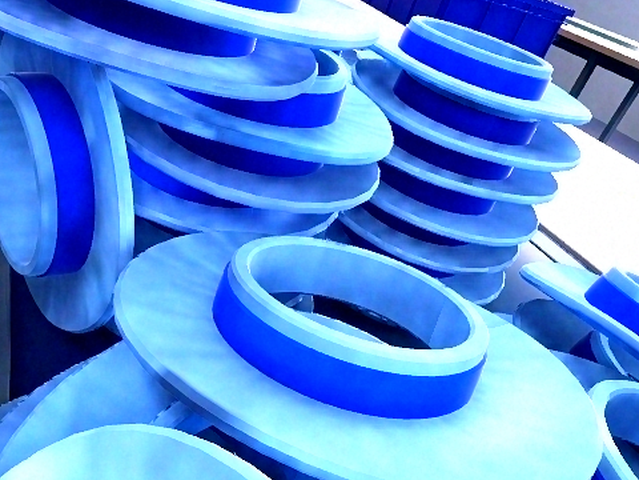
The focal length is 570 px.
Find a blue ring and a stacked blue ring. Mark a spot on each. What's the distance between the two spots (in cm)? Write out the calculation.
Blue ring: pixel (380, 416), depth ≈ 13.3 cm
Stacked blue ring: pixel (462, 75), depth ≈ 27.9 cm
Gap in the image plane ≈ 14.4 cm
Depth gap = 27.9 - 13.3 = 14.6 cm
Total distance = √(gap in the image plane² + depth gap²) = √(14.4² + 14.6²) = 20.5 cm
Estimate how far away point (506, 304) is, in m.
0.391
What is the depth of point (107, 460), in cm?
10.5
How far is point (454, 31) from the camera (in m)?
0.336
